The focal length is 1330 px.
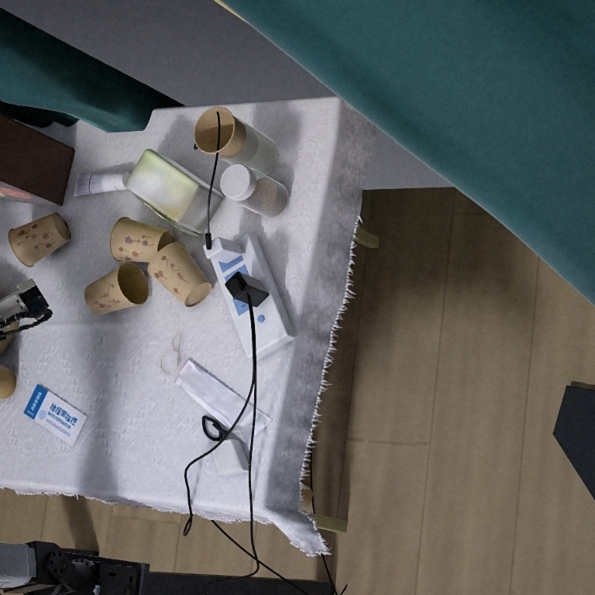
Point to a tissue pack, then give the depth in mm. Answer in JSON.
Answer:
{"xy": [156, 185], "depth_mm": 2045}

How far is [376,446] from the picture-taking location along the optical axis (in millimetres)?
2685

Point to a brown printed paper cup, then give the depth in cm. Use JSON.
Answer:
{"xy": [48, 232], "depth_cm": 217.1}

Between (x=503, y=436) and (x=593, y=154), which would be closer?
(x=593, y=154)

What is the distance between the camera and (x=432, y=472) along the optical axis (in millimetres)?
2613

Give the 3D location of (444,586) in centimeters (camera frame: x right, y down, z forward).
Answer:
(28.1, 55.3, 255.2)

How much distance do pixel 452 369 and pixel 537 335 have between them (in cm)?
18.6

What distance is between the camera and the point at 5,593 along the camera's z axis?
10.101 feet

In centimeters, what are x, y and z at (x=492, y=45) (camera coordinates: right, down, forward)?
(15.9, -20.6, 108.8)

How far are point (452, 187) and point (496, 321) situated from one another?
301mm

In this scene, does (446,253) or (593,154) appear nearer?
(593,154)

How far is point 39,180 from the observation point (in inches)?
85.91

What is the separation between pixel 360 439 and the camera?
8.878ft

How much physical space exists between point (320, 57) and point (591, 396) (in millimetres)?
1561

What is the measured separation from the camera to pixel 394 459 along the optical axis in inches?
104.69

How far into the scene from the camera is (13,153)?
83.67 inches

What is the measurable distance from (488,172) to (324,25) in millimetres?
336

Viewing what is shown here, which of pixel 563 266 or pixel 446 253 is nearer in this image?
pixel 563 266

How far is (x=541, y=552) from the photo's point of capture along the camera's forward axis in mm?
2472

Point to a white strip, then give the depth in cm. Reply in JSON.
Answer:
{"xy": [190, 373], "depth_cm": 203.2}
